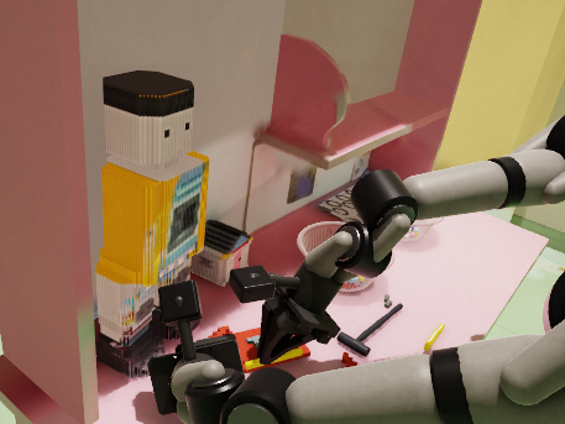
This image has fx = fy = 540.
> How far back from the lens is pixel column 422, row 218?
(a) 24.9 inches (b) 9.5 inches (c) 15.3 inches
(a)
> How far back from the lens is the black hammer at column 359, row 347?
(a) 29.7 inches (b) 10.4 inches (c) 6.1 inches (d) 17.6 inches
(a)
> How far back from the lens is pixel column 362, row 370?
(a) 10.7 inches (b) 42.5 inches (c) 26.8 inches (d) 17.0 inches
(d)
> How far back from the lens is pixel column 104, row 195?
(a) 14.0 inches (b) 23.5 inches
(b)
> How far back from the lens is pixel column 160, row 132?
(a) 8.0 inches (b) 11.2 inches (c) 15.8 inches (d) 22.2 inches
(d)
